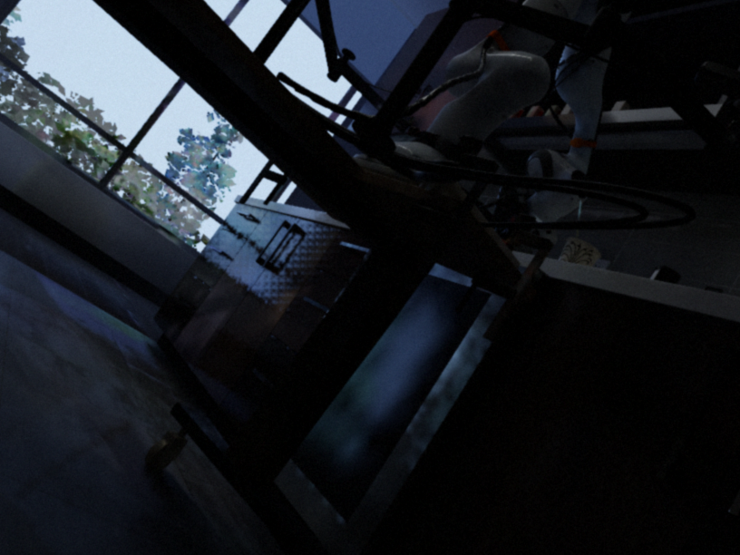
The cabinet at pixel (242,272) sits 2.76 meters from the camera.
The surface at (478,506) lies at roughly 1.22 meters from the camera.
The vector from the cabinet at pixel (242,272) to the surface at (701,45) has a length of 1.85 meters.
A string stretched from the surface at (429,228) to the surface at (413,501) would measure 0.56 meters.
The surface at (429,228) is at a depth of 1.17 meters.
